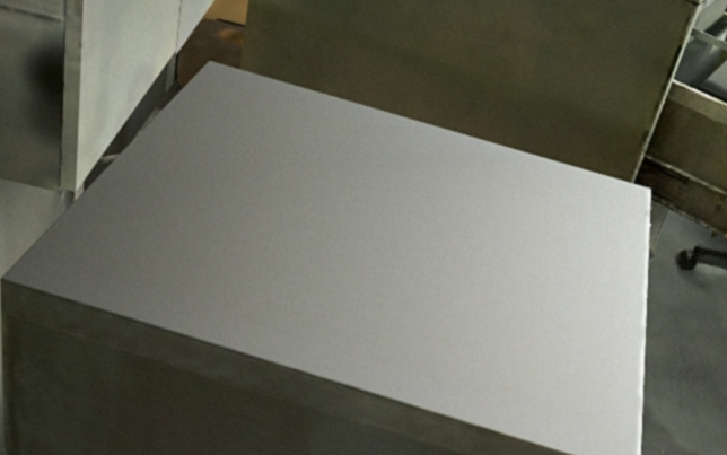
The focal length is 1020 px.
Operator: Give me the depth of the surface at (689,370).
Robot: about 3197 mm
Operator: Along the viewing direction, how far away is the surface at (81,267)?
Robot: about 772 mm
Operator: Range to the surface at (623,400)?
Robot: about 751 mm
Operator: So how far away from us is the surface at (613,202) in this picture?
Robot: about 965 mm
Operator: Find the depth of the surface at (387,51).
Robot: about 1574 mm
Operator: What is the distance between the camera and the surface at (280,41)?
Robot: about 1694 mm
